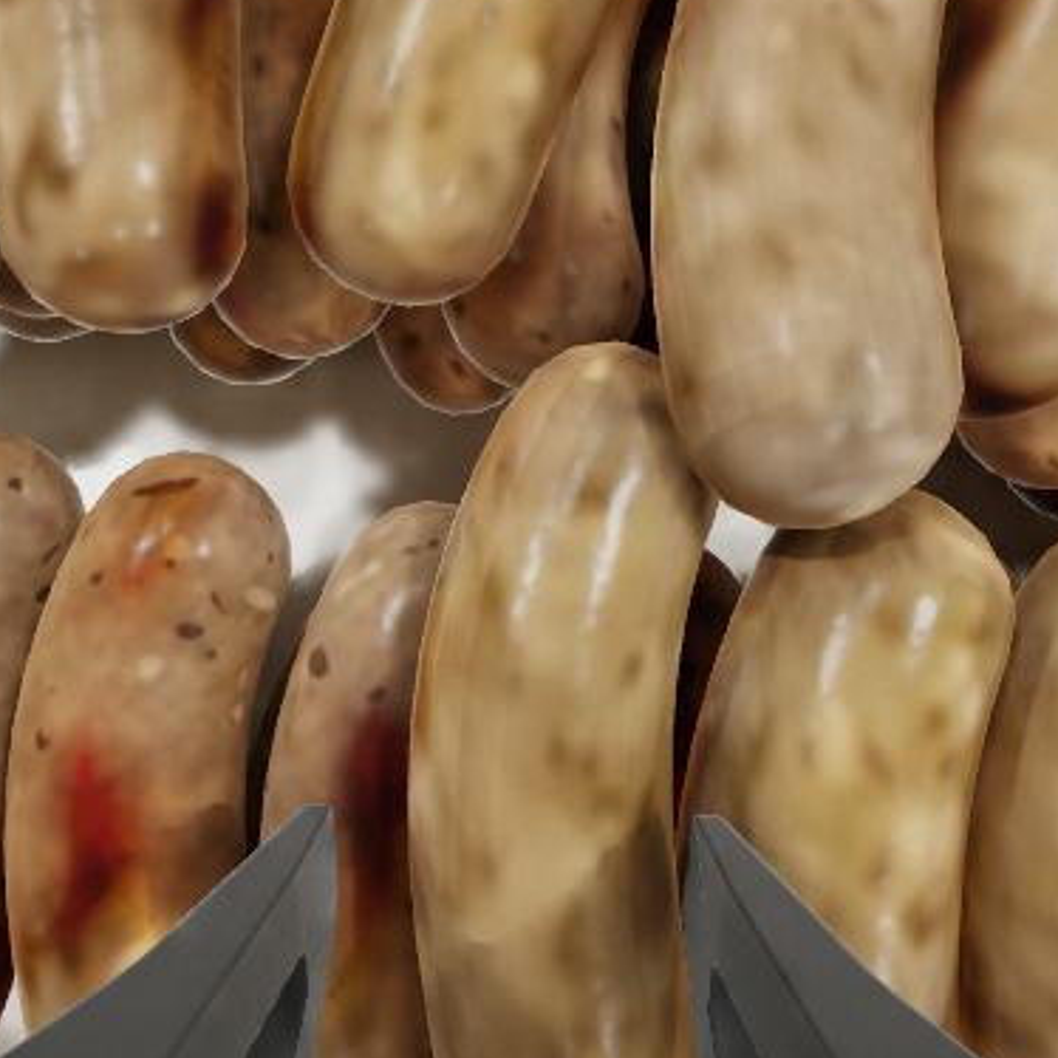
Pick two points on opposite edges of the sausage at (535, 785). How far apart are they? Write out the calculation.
Real span: about 3.2 cm
Edge pixels: (407, 781), (672, 790)
Apparent span = sqrt((672 - 407)^2 + (790 - 781)^2) = 265 px
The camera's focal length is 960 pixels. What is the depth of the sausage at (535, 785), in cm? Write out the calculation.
Depth = focal length * real span / apparent span = 960 * 3.2 / 265 = 11.6 cm
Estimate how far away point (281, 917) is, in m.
0.083
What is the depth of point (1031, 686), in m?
0.119
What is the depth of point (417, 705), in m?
0.116
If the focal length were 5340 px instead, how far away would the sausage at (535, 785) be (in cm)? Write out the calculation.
Depth = focal length * real span / apparent span = 5340 * 3.2 / 265 = 64.5 cm
